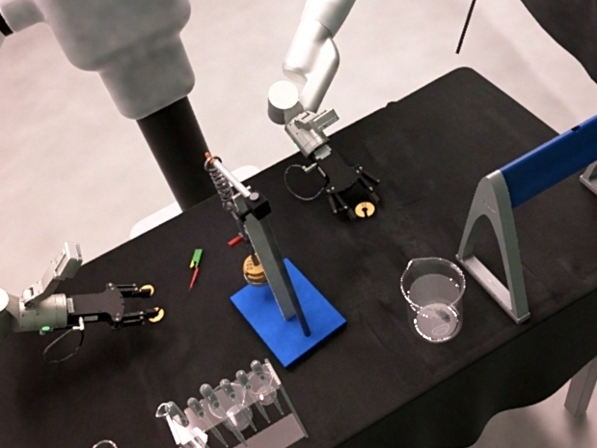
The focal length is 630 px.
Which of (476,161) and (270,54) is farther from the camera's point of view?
(270,54)

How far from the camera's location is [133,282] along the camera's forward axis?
3.995ft

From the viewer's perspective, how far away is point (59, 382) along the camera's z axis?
1.11 m

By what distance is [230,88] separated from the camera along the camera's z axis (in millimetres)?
2795

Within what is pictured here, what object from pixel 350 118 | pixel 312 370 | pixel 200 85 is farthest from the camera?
pixel 200 85

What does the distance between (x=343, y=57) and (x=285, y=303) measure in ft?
6.34

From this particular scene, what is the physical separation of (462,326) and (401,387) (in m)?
0.14

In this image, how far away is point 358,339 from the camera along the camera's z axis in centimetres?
104.2

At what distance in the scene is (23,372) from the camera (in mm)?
1137

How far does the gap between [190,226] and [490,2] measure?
6.861ft

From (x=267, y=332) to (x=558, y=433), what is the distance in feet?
3.13

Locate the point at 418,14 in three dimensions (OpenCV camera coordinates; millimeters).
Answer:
(535, -935, 2849)

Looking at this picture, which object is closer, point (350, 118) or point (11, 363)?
point (11, 363)

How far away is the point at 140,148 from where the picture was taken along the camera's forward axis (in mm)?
2664

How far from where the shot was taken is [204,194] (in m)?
1.59

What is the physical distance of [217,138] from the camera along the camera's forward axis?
260.0cm

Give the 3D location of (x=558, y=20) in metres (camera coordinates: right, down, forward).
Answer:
(0.884, -0.690, 2.171)
